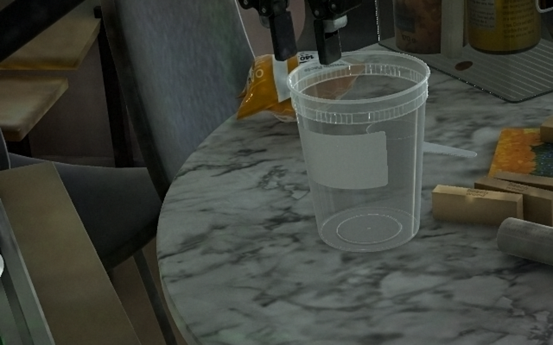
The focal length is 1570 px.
<question>what is distance of the large plastic cup @ (351, 177) to the camera
Options: 3.58 m | 1.23 m | 2.10 m | 0.72 m</question>
<answer>1.23 m</answer>
<question>In this picture, how far from the camera is the block @ (483, 200)?
Options: 2.08 m | 1.28 m</question>
<answer>1.28 m</answer>
<question>The surface at (102, 115) to the surface at (255, 290), how far?
Options: 4.35 m | 1.96 m | 2.92 m</question>
<answer>1.96 m</answer>
<question>How much distance separates the camera from the small tube @ (511, 235)?
Options: 0.70 m | 1.22 m</question>
<answer>1.22 m</answer>
<question>What's the range from the camera to the surface at (178, 259)?
Options: 1.29 m | 0.72 m</question>
<answer>1.29 m</answer>
<question>camera to the surface at (102, 115) distance pls
Options: 6.05 m | 1.63 m | 3.14 m</question>
<answer>3.14 m</answer>
<question>In this picture, how far from the camera is the surface at (235, 81)?
Options: 3.45 m | 0.93 m | 2.22 m | 1.44 m</question>
<answer>2.22 m</answer>
<question>Checking: how far is the small tube @ (511, 235) from the large plastic cup @ (351, 177)?
Options: 0.09 m | 0.13 m | 0.06 m</question>
<answer>0.13 m</answer>
